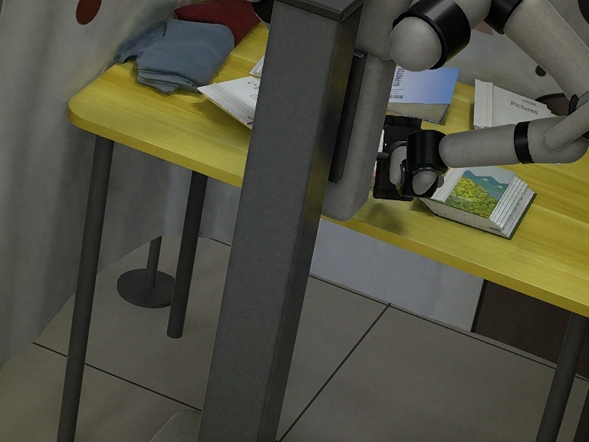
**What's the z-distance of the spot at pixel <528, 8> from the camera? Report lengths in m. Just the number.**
2.9

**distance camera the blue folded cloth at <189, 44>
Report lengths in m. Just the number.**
3.6

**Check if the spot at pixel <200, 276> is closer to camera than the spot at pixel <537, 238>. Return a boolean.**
false

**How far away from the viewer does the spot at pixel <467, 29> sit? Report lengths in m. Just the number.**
2.9

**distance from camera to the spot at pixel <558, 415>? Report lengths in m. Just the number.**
3.3

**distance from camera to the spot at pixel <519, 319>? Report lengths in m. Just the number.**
3.9

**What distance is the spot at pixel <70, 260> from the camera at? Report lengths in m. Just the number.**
3.8

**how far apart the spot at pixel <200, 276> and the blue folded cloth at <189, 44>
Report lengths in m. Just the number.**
0.9

